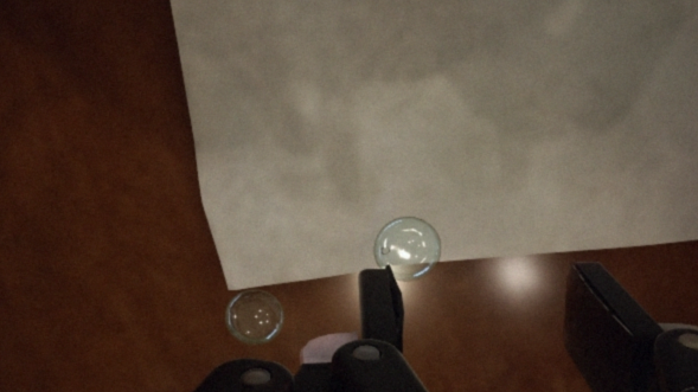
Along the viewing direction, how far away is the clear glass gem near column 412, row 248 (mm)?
Somewhere near 210 millimetres.

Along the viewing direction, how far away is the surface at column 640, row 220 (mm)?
Somewhere near 219 millimetres.

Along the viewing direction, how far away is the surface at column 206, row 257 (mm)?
Somewhere near 220 millimetres.

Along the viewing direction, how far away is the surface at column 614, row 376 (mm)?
Somewhere near 139 millimetres.

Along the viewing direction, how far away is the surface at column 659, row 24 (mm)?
Somewhere near 204 millimetres.

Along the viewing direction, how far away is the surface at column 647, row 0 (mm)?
Somewhere near 202 millimetres.

